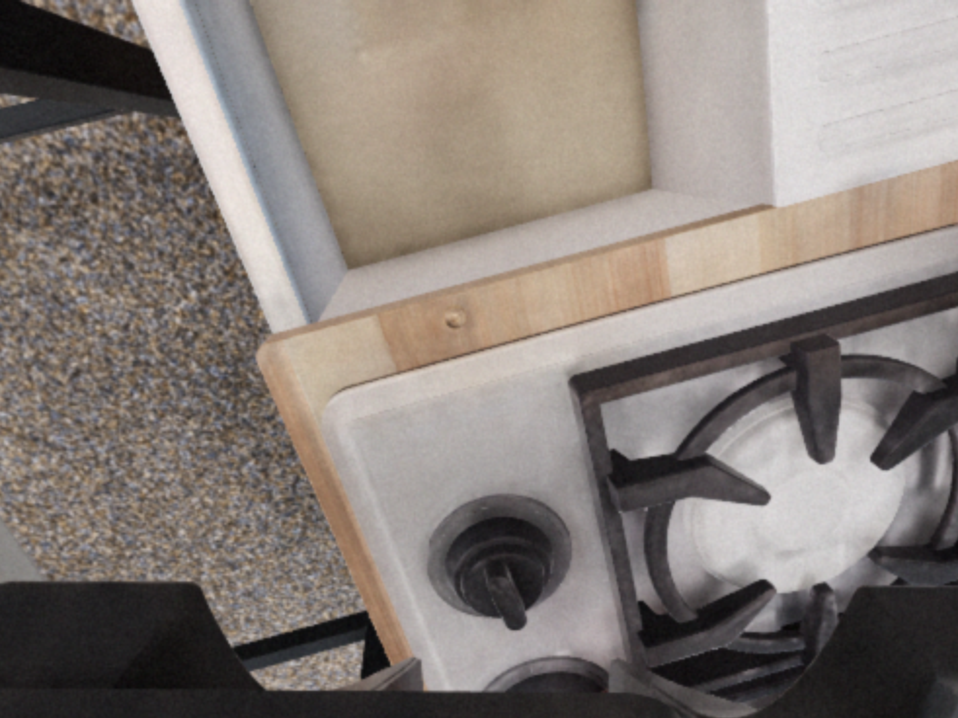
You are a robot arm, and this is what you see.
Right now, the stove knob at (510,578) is 29 mm from the gripper tips.
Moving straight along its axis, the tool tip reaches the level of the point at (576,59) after 168 mm.
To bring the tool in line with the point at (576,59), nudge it right.
